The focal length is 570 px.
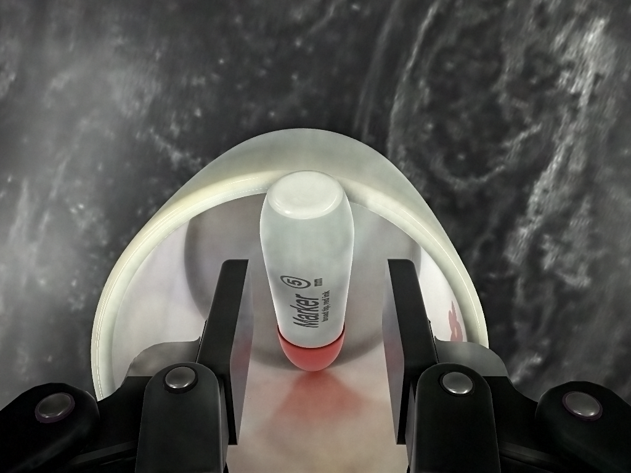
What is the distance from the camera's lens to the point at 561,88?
214mm

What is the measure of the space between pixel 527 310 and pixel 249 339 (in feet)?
0.467

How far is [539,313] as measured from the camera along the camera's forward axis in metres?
0.233

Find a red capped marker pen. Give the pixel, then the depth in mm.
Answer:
[320,257], 117 mm

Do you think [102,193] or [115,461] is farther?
[102,193]

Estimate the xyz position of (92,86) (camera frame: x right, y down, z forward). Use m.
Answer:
(-0.084, -0.057, 0.214)

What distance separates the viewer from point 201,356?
0.102m

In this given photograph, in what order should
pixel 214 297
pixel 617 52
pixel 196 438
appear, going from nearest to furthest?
1. pixel 196 438
2. pixel 214 297
3. pixel 617 52

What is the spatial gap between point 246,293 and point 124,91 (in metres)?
0.125

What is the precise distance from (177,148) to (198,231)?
33 millimetres

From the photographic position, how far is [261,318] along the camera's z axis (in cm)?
22.8

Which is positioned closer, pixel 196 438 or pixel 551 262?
pixel 196 438

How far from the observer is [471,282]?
12.1 centimetres

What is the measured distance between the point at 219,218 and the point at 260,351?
5.7cm

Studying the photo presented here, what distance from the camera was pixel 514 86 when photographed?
0.213 m

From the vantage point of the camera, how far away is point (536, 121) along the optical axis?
0.216 metres

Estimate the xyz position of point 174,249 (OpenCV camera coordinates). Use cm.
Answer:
(-4.9, 0.5, 19.7)

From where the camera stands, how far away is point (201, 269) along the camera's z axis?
0.224 meters
